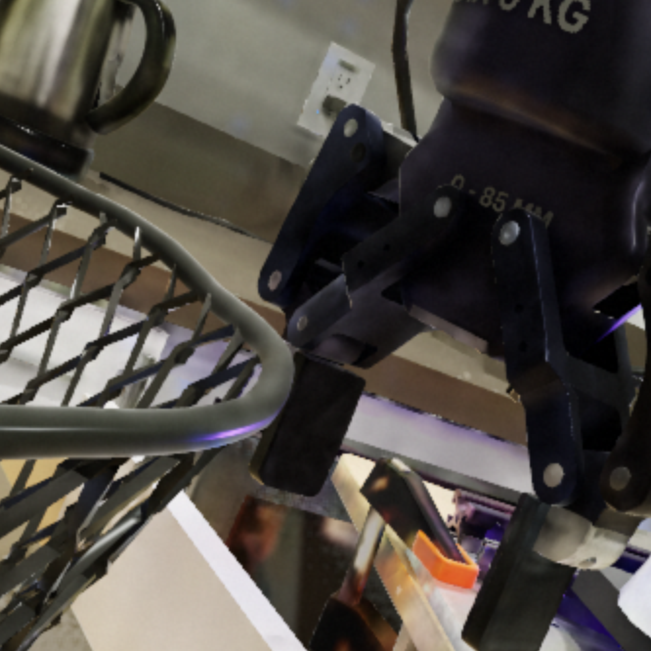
From the camera, how far is the black mesh bin at <63, 429>? Estimated at 0.07 m.
What is the true 3D distance from the silver electric kettle at <77, 14> to the black mesh bin at <63, 429>? Roughly 1.32 m in a straight line.
What's the range from the camera to the silver electric kettle at <77, 14>? Somewhere near 1.34 m.
is the spot at pixel <286, 143> closer than 3 m to the camera
(yes/no) Yes.
Estimate the distance between the camera and the spot at pixel <196, 200>. Estimated at 1.71 m.
How much farther than the spot at pixel <616, 280> is the spot at pixel <446, 378> from the camera? The spot at pixel <446, 378> is 0.90 m farther back.
Work out whether the spot at pixel <348, 20> or the spot at pixel <26, 92> is the more distant one. The spot at pixel <348, 20> is further.
Could you check if the spot at pixel <284, 524> is closer to the camera than 0.7 m? (yes/no) No.
